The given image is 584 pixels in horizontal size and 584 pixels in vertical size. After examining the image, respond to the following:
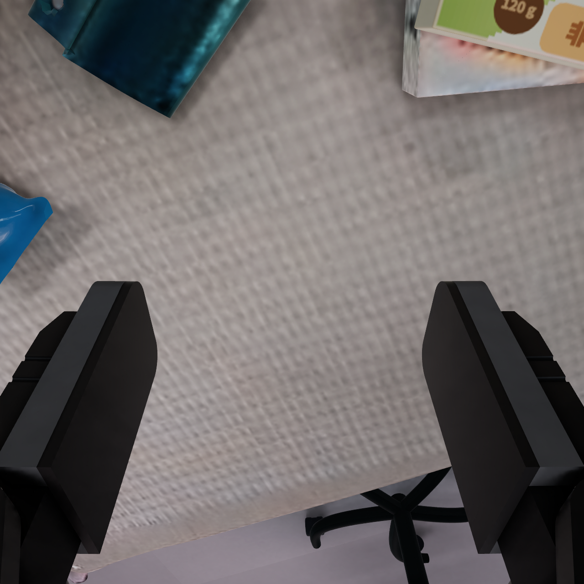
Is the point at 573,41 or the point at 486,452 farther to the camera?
the point at 573,41

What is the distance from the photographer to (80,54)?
199 mm

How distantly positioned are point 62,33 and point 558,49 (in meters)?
0.189

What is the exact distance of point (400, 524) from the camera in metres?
1.265

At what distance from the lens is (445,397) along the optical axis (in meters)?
0.081

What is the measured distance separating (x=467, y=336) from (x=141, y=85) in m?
0.189

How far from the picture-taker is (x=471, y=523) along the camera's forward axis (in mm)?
70

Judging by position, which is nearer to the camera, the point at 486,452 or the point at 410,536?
the point at 486,452

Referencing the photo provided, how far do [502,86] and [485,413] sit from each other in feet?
0.595

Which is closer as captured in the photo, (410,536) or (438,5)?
(438,5)

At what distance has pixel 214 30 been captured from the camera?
202 mm

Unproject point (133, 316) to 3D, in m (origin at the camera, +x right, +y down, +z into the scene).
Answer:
(-0.027, 0.004, 0.080)

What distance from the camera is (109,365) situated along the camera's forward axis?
70 mm

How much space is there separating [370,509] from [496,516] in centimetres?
140.6

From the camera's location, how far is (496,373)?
64 mm

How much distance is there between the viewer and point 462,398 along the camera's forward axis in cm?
7.3

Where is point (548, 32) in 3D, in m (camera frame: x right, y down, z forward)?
(0.089, -0.090, 0.167)
